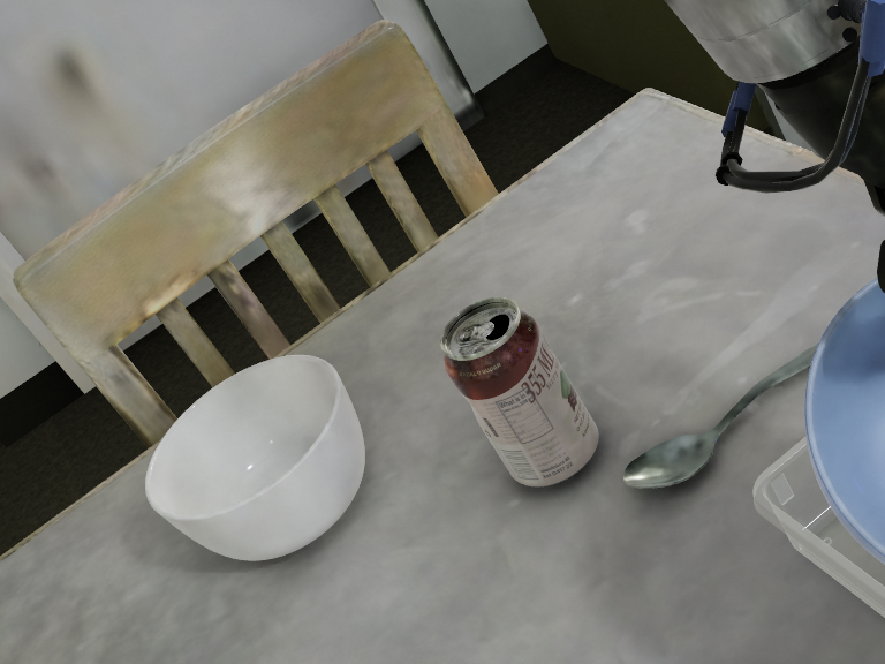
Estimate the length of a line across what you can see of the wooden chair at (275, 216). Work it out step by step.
Real size ≈ 41.4 cm
Edge pixels: (76, 362), (442, 95)
Size in the image = √((442 - 76)² + (362 - 95)²) = 453 px
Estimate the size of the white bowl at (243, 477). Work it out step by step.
Real size ≈ 14.3 cm
Edge pixels: (190, 537), (343, 383)
Size in the image = √((343 - 190)² + (537 - 383)²) = 217 px
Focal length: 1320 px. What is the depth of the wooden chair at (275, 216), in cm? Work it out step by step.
Distance = focal length · real size / size in the image = 1320 · 41.4 / 453 = 120.6 cm
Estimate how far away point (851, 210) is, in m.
0.959
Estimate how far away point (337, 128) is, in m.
1.236
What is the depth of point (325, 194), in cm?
124.7
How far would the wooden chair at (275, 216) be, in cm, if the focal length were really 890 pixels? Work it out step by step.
Distance = focal length · real size / size in the image = 890 · 41.4 / 453 = 81.3 cm
